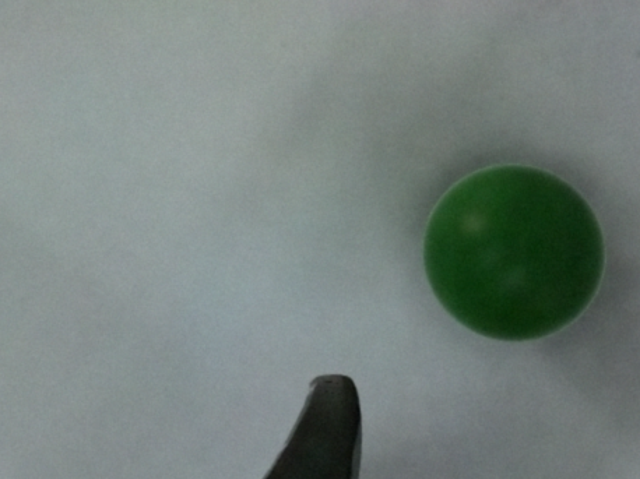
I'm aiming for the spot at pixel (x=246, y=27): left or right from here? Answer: left
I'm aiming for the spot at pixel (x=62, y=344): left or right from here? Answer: left
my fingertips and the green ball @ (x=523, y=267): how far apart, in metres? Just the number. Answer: 0.047
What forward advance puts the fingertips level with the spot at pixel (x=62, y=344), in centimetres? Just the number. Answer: 8.2
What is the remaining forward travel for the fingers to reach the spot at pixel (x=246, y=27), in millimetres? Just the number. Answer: 104
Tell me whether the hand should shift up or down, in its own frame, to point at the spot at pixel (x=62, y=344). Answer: down
